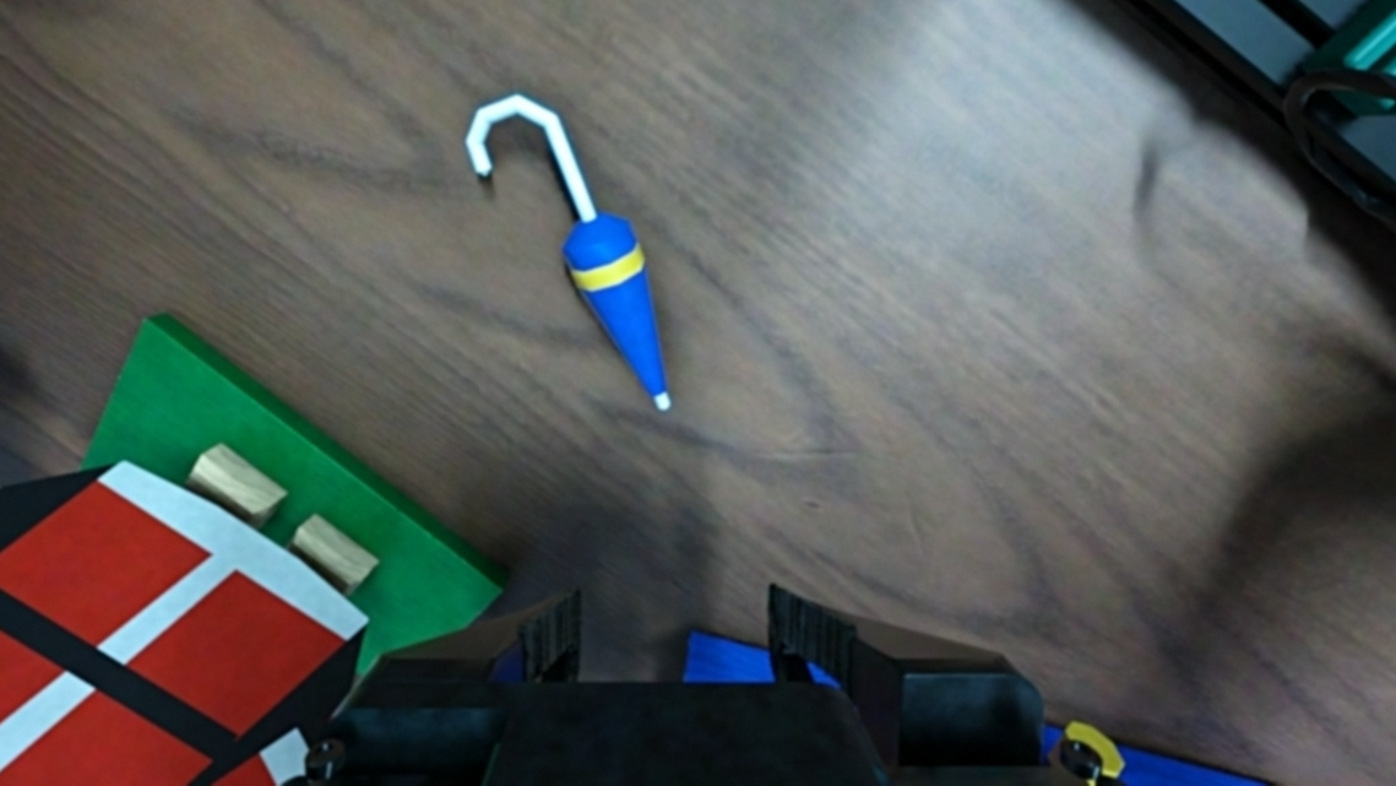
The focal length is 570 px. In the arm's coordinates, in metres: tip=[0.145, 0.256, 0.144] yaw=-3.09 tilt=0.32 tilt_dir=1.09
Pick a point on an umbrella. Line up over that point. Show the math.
Umbrella: pixel (619, 259)
Where the gripper would land: (702, 443)
Error right in the picture ≈ -0.028 m
Error up in the picture ≈ 0.083 m
Picture right, in the arm's axes = (cos(yaw), sin(yaw)) = (cos(-3.09), sin(-3.09)) = (-0.999, -0.052)
Picture up, in the arm's axes = (-sin(yaw), cos(yaw)) = (0.052, -0.999)
Move = error right * picture right + error up * picture up = -0.028 * (-0.999, -0.052) + 0.083 * (0.052, -0.999) = (0.032, -0.081) m
Target = tip + move = (0.145, 0.256) + (0.032, -0.081) = (0.177, 0.175) m
Distance to move = sqrt(0.032^2 + (-0.081)^2) = 0.087 m
Already lined up (within 0.02 m)? 0.087 >= 0.02, so no
